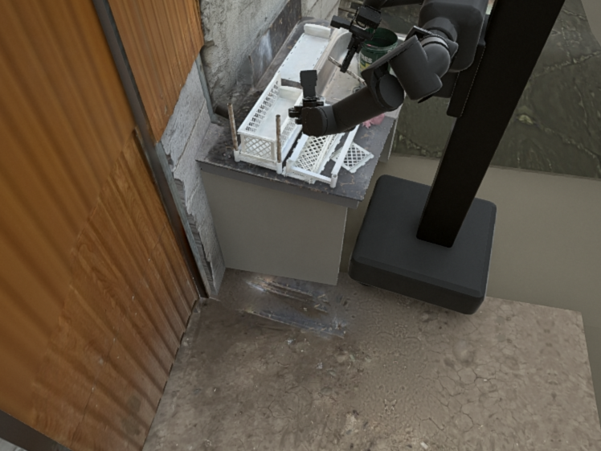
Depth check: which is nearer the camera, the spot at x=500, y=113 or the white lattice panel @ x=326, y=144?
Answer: spot at x=500, y=113
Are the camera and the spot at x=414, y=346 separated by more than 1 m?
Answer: yes
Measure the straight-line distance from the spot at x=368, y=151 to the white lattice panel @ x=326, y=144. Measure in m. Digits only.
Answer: 0.16
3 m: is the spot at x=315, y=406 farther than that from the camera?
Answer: no
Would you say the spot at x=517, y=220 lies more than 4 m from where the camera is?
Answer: no
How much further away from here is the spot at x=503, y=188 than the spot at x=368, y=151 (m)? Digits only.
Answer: 0.88
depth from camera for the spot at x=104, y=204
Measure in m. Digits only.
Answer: 1.28
